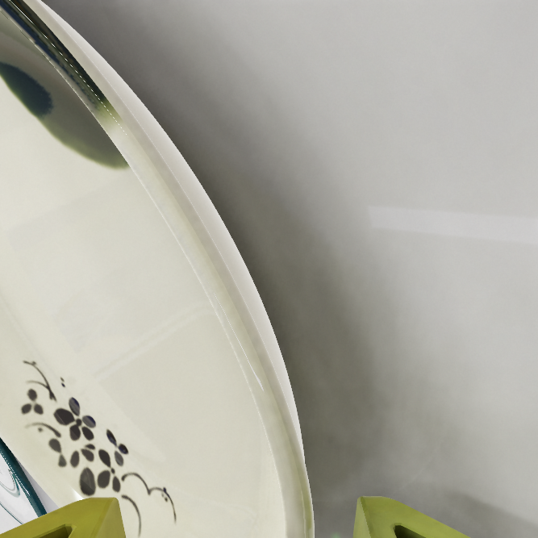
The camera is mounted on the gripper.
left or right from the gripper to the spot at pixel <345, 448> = right
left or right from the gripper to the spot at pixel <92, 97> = left
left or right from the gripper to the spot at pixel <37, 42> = left
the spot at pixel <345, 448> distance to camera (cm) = 13
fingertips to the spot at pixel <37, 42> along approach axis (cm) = 2
